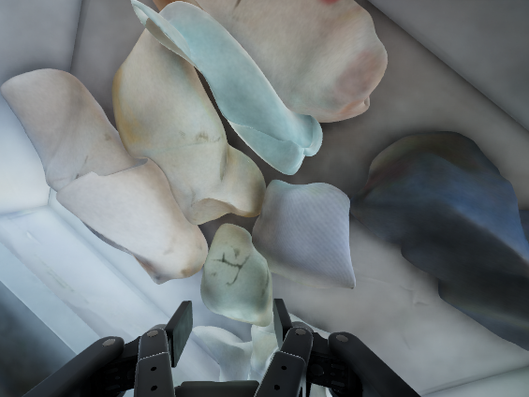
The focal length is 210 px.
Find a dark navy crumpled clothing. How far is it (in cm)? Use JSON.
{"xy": [502, 270], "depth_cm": 8.3}
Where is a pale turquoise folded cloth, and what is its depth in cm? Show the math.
Location: (275, 122)
Endpoints: (160, 11), (306, 156)
Apparent span = √((306 - 160)² + (156 - 11)²) = 206 px
Physical span ≈ 8.9 cm
Depth = focal length × physical span / apparent span = 210 × 8.9 / 206 = 9.1 cm
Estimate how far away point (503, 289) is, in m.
0.09
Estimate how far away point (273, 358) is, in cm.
8.1
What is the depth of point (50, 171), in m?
0.16
